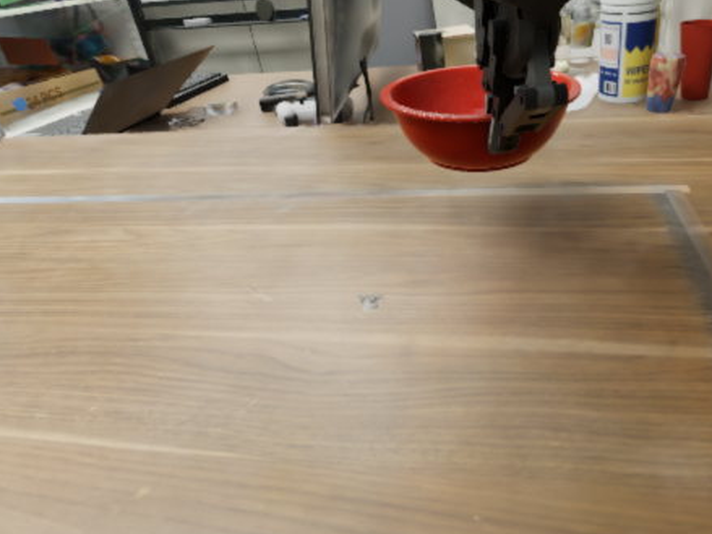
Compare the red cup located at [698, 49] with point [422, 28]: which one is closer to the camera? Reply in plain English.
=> The red cup located at [698, 49], I think.
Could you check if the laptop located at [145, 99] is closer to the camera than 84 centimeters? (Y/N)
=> N
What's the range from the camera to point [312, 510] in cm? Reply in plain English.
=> Maybe 27 centimeters.
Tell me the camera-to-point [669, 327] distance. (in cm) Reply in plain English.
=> I'd estimate 33 centimeters.
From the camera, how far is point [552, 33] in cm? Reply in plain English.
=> The camera is 25 centimeters from point [552, 33].
